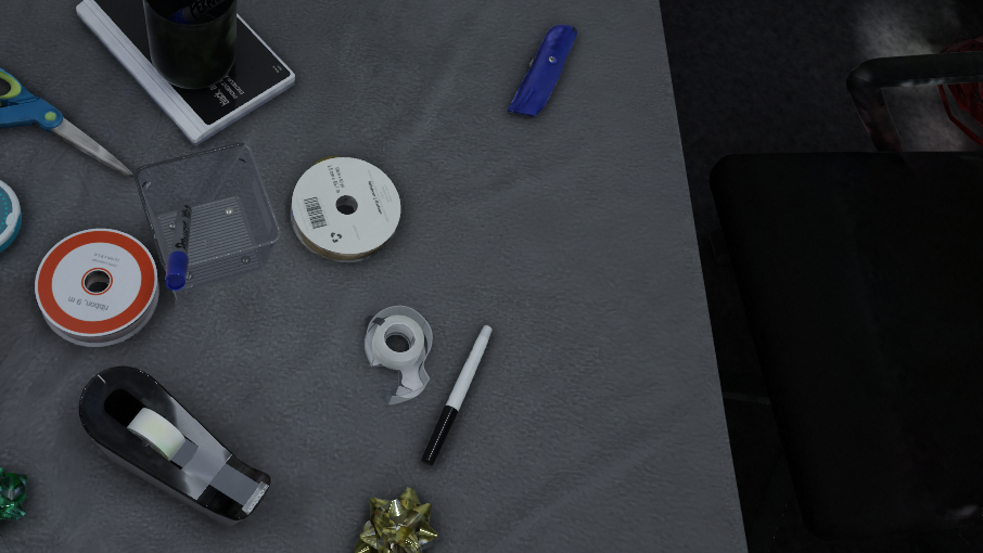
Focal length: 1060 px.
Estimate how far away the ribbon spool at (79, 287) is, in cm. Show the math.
Physical size ~ 10.1 cm
Edge pixels: (34, 287), (159, 287)
Size in pixels = 159 - 34 = 125 px
Distance from the camera = focal length * physical size / size in pixels = 1060 * 10.1 / 125 = 85.6 cm
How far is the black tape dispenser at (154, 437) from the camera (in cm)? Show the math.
Physical size ~ 15.9 cm
Edge pixels: (88, 381), (247, 516)
Size in pixels = sqrt((247 - 88)**2 + (516 - 381)**2) = 209 px
Distance from the camera = focal length * physical size / size in pixels = 1060 * 15.9 / 209 = 80.6 cm
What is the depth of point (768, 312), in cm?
132.1
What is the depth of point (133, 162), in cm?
98.3
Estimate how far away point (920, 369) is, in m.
1.314
